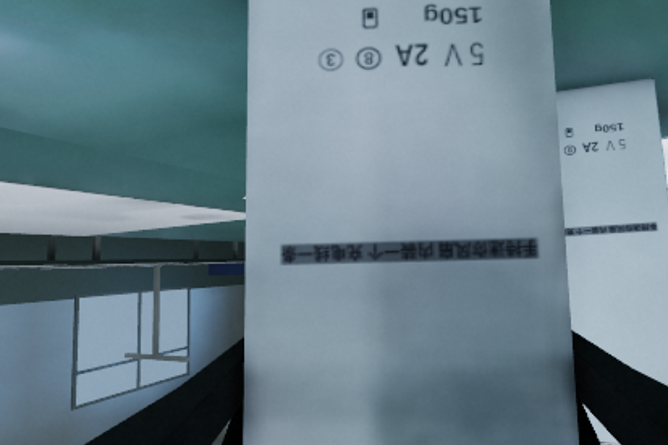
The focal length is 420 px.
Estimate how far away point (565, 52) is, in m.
0.184
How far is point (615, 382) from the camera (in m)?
0.073
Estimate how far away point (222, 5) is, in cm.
14.1
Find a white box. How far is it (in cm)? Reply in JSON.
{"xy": [395, 138], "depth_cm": 9.1}
